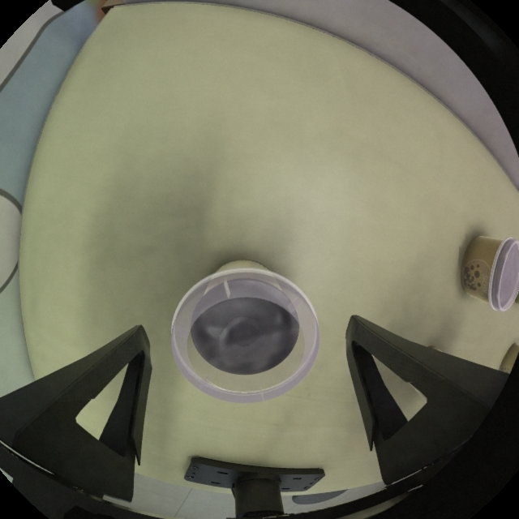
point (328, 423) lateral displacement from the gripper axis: 9.0 centimeters right
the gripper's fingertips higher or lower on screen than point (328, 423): higher
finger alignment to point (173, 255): 5.2 centimeters left; 0.3 centimeters up
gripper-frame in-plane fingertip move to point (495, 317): 38.9 centimeters right; 10.8 centimeters down
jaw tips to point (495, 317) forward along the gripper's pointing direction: 5.2 centimeters
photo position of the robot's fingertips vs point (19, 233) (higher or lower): lower
